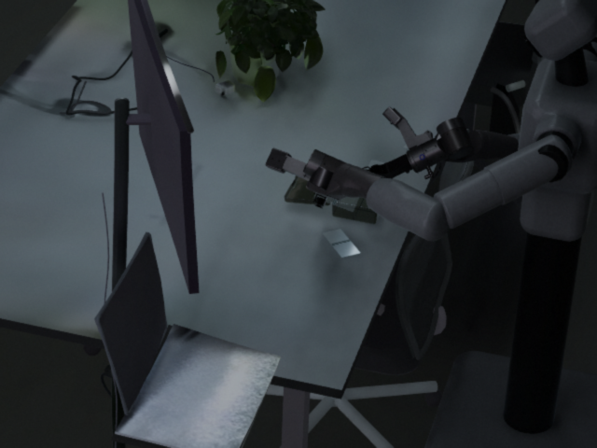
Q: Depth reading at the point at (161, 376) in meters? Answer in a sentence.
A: The camera is separated from the point at (161, 376) by 3.66 m.
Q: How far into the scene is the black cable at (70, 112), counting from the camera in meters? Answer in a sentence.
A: The distance between the lens and the black cable at (70, 112) is 4.73 m.
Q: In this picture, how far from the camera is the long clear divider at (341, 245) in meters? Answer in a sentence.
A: The z-distance from the camera to the long clear divider at (341, 245) is 4.27 m.
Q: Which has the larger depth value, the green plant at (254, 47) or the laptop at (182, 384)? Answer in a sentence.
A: Of the two, the green plant at (254, 47) and the laptop at (182, 384), the farther is the green plant.
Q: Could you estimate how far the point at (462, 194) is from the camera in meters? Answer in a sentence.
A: The point at (462, 194) lies at roughly 3.78 m from the camera.
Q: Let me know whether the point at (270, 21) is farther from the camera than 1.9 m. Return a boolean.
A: True
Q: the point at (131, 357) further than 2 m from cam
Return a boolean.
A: True
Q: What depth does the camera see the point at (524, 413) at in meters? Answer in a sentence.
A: The z-distance from the camera to the point at (524, 413) is 4.45 m.
